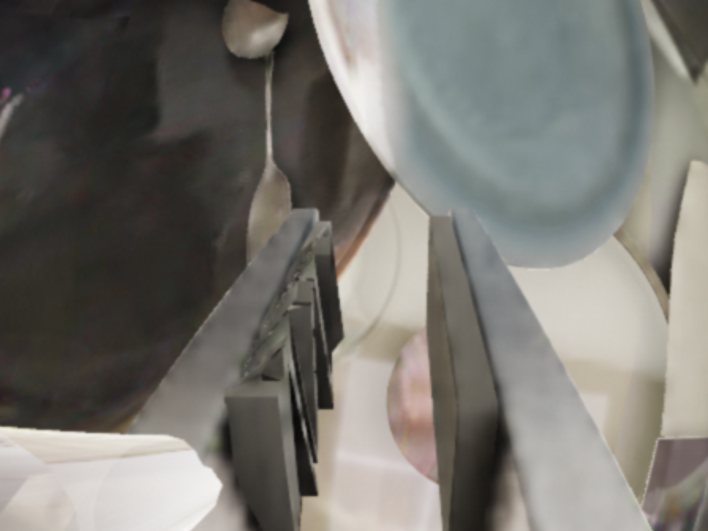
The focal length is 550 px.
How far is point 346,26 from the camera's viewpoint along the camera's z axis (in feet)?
0.42

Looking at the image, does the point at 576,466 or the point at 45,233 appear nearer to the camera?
the point at 576,466

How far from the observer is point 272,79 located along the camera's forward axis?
21.5 centimetres

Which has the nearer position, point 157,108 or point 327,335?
point 327,335

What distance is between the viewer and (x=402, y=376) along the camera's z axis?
0.18 meters

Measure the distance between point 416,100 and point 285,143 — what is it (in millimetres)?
70

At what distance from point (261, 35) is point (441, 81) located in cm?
9.7

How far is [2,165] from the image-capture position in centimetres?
19.7

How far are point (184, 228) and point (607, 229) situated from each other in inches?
6.22

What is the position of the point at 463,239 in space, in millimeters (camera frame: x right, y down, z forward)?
(14, -3, 68)

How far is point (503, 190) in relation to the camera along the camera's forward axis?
0.17 m

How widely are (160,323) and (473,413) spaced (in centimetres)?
15.2

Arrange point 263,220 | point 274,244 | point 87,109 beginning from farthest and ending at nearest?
point 87,109 → point 263,220 → point 274,244

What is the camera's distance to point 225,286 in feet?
0.58

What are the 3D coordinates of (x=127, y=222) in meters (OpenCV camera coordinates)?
(-0.082, -0.016, 0.186)

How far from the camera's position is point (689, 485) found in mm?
167

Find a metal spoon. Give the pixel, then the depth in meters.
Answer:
(239, 30), 0.226 meters

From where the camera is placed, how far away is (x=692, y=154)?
22.3 cm

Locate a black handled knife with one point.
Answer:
(685, 424)
